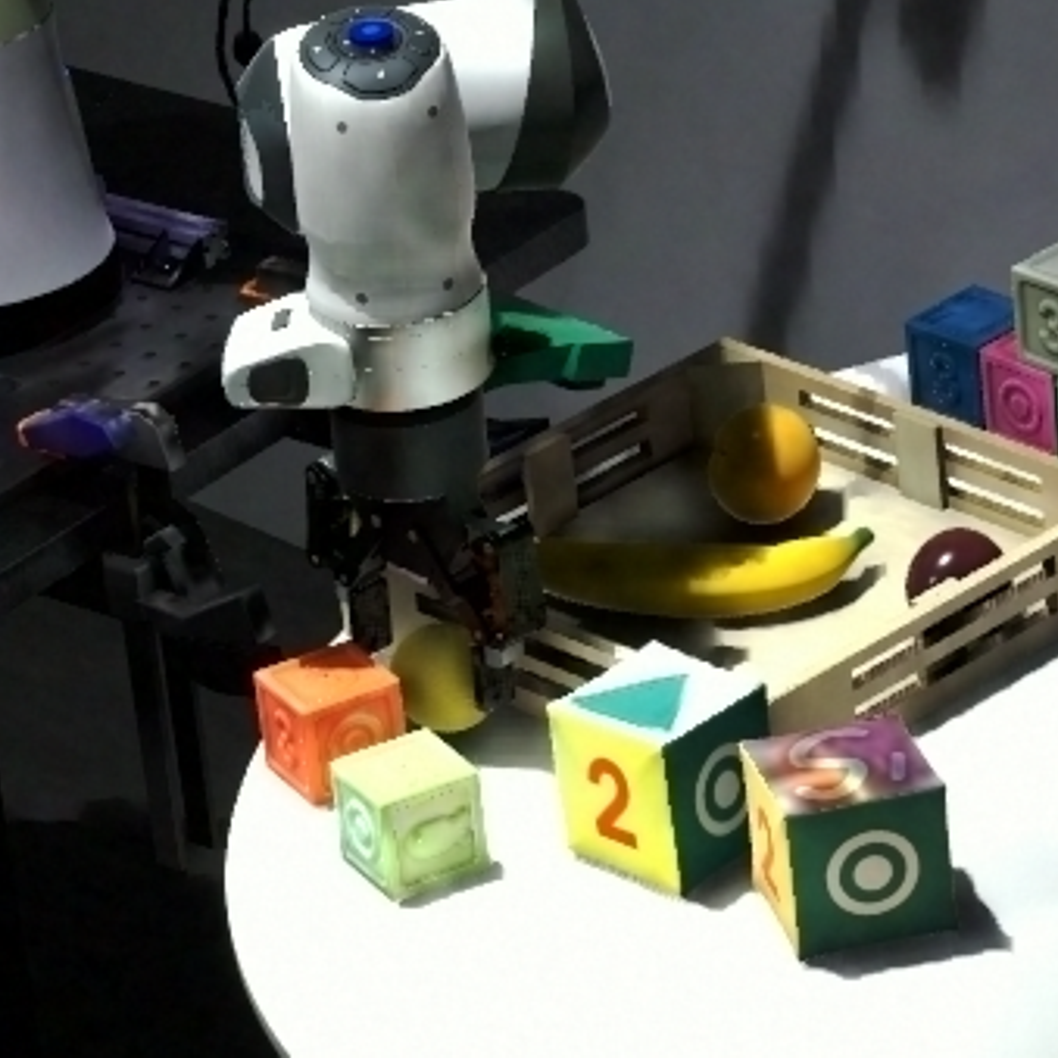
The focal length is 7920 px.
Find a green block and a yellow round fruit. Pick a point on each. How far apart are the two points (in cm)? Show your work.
Green block: pixel (401, 816), depth ≈ 374.1 cm
Yellow round fruit: pixel (750, 450), depth ≈ 401.4 cm
Gap across the image ≈ 24.4 cm
Depth gap = 401.4 - 374.1 = 27.3 cm
Distance = sqrt(gap across the image^2 + depth gap^2) = sqrt(24.4^2 + 27.3^2) = 36.6 cm
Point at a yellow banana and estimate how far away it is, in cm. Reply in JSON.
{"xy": [694, 578], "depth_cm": 394.4}
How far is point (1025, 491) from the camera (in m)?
3.996
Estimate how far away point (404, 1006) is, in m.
3.671
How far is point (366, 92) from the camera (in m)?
3.723
